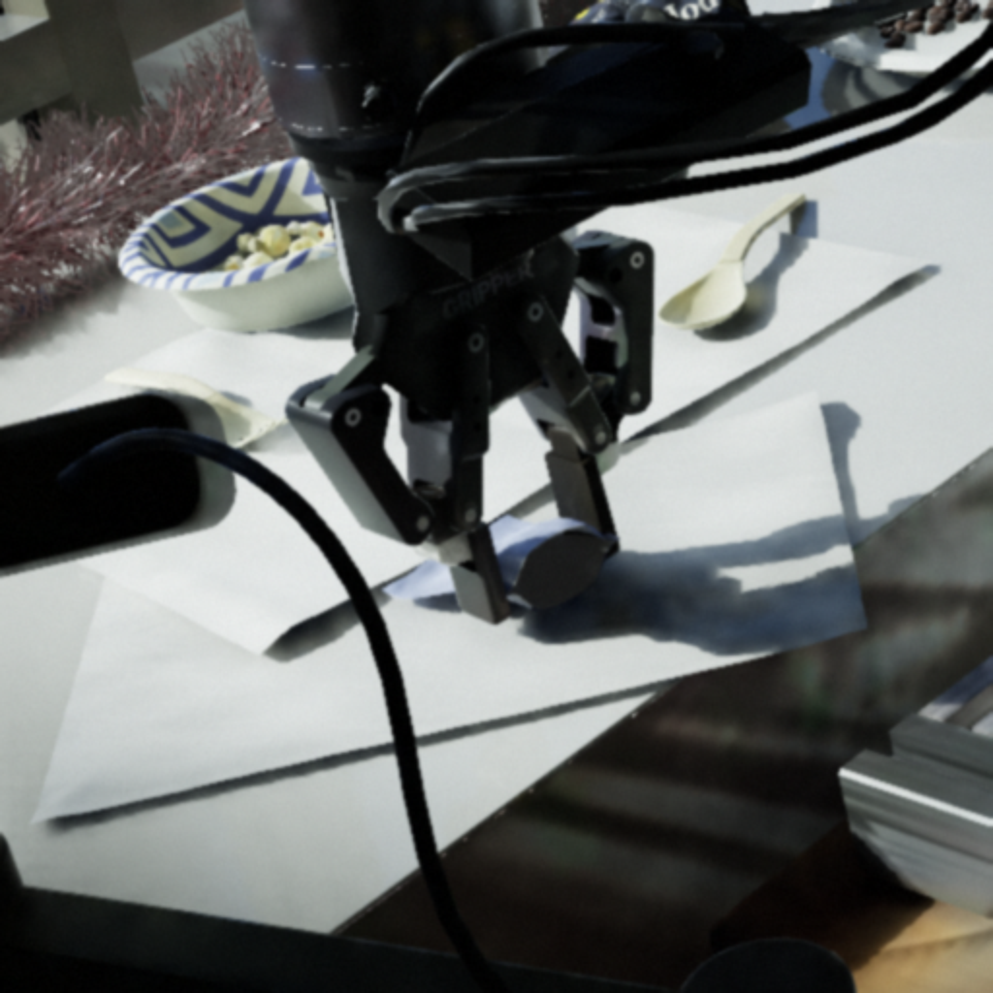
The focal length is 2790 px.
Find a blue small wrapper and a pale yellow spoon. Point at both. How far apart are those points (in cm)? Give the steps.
Blue small wrapper: pixel (549, 553), depth: about 96.6 cm
Pale yellow spoon: pixel (699, 309), depth: about 114.1 cm
Gap in the image plane: about 11.6 cm
Depth gap = 114.1 - 96.6 = 17.5 cm
Distance = sqrt(gap in the image plane^2 + depth gap^2) = sqrt(11.6^2 + 17.5^2) = 21.0 cm
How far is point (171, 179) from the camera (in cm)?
137.3
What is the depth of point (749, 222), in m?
1.190
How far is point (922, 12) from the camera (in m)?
1.405
